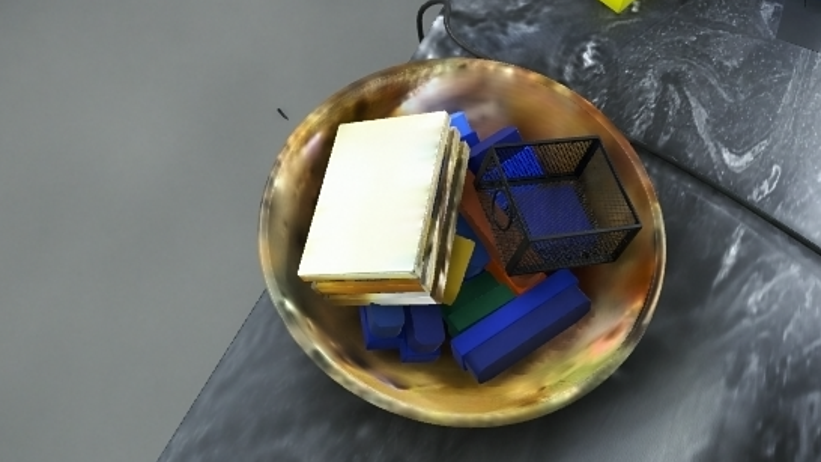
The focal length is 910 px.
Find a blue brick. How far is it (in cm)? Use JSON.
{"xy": [492, 334], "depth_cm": 79.4}
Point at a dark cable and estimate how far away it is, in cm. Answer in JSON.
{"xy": [659, 155], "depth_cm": 92.3}
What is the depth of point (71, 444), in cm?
174.6
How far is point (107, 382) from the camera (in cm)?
180.3
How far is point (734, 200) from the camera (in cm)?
90.3
